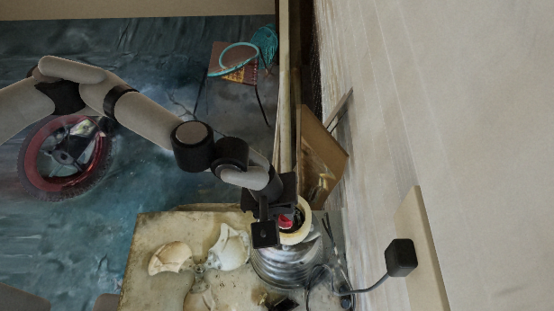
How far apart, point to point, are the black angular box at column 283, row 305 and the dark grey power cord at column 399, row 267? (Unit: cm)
44.4 centimeters
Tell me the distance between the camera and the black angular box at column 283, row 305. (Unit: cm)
77.3 centimeters
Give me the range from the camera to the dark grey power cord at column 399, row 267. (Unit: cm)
39.5 centimeters
